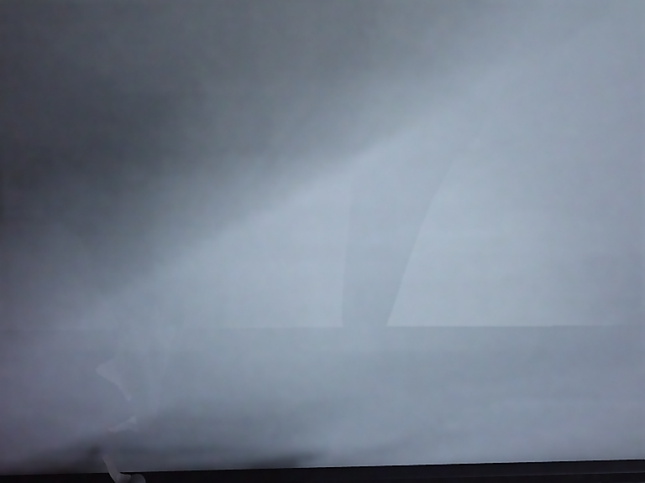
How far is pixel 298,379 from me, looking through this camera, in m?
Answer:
about 0.07 meters
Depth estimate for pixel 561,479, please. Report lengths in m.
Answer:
about 0.12 meters
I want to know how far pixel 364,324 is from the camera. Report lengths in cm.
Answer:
about 6 centimeters
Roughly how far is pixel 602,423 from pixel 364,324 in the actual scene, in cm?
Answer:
about 6 centimeters
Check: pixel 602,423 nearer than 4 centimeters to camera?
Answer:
no
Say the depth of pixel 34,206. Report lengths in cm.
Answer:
about 4 centimeters
